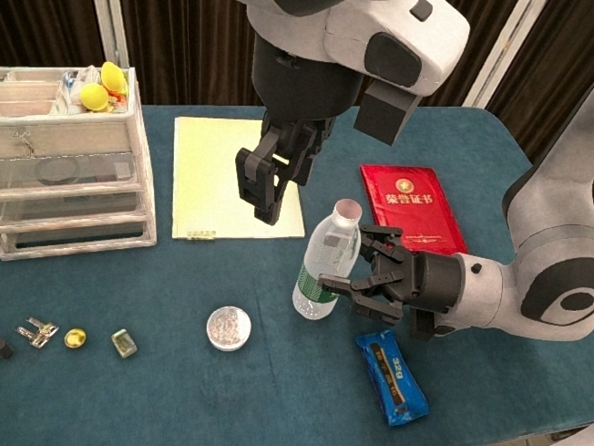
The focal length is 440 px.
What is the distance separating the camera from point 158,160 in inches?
30.83

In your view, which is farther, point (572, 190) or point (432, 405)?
point (432, 405)

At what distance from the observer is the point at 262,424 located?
21.23 inches

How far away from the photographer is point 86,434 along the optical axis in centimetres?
50.5

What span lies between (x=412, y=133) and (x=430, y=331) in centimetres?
50.7

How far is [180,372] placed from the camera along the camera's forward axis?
0.563 m

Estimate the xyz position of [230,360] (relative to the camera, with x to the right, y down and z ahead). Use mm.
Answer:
(-88, 184, 582)

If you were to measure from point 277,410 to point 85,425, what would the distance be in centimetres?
22.6

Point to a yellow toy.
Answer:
(114, 78)

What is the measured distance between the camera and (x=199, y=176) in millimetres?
768

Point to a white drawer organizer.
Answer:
[27, 137]

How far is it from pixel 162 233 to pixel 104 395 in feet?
0.816

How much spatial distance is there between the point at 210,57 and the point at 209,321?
2.587ft

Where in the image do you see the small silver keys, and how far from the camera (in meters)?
(43, 326), 0.569 meters

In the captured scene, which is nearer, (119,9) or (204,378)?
(204,378)

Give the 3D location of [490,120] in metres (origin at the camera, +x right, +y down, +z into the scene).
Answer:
(0.456, -0.240, 1.020)

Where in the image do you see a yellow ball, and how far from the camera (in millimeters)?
(95, 101), 525 millimeters

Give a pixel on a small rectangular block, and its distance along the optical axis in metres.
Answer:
(122, 347), 0.554 metres

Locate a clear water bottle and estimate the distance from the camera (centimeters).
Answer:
[328, 259], 50.5 centimeters

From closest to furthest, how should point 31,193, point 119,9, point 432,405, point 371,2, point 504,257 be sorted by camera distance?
1. point 371,2
2. point 31,193
3. point 432,405
4. point 504,257
5. point 119,9

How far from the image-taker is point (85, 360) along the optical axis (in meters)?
0.554

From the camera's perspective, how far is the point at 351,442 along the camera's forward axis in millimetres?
542

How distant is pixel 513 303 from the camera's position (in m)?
0.514
